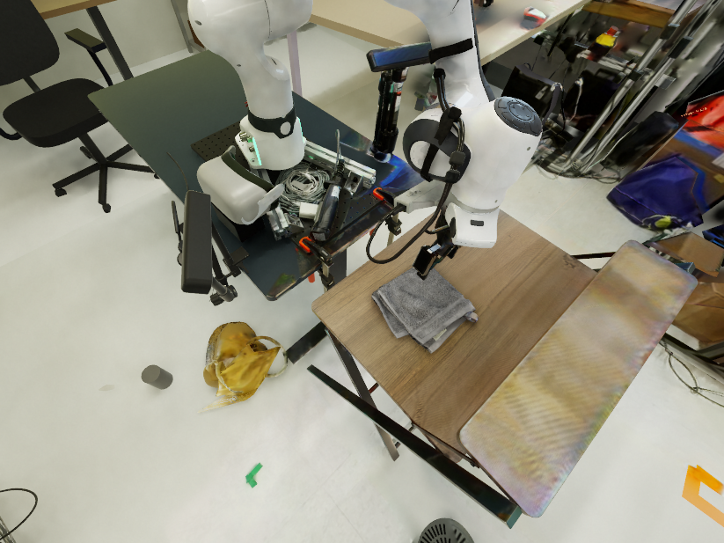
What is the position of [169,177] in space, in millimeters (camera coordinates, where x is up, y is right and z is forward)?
(287, -597, 921)

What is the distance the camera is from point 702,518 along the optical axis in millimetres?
1198

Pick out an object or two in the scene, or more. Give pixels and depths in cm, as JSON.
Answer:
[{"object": "gray cloth", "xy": [435, 322], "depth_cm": 73.1}, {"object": "yellow bag", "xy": [237, 349], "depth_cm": 125.6}]

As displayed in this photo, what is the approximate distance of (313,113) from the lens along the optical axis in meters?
1.133

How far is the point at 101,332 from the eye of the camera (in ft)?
4.497

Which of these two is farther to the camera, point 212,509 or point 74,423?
point 74,423

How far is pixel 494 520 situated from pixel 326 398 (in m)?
0.733

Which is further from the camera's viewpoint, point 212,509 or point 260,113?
point 212,509

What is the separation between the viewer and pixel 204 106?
113.4 centimetres

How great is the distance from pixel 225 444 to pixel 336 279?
795mm

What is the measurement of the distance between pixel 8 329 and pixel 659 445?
2.881m

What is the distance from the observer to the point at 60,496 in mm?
1030

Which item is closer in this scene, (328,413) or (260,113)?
(260,113)

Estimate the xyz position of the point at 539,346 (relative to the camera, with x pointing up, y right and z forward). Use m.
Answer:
(-0.140, 0.323, 0.604)

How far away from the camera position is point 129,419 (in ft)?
3.894

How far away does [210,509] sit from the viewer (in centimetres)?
105.9

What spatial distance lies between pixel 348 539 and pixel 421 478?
1.086ft

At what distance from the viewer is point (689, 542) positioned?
1155 millimetres
